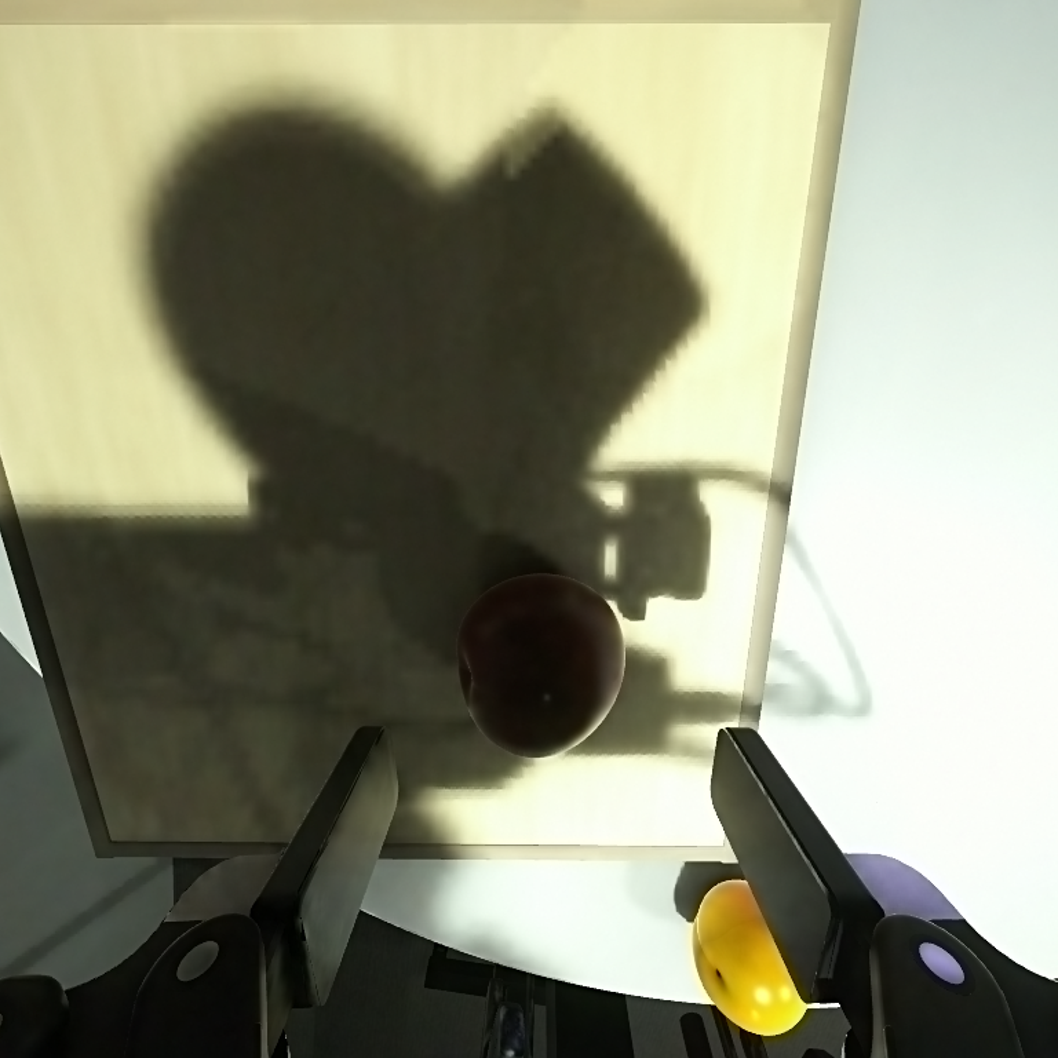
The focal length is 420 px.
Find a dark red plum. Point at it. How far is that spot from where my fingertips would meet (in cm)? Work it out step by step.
Where the fingertips would meet: pixel (553, 735), depth ≈ 10.5 cm
Dark red plum: pixel (558, 679), depth ≈ 10.6 cm
Ahead = object depth − fingertip depth = 10.6 − 10.5 = 0.1 cm
Right of the fingertips ≈ 0.1 cm
Down from the fingertips ≈ -1.3 cm
Total distance = √(ahead² + right² + down²) = √(0.1² + 0.1² + (-1.3)²) = 1.3 cm
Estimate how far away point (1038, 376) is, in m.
0.18
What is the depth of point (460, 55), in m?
0.12
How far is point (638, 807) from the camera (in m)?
0.17
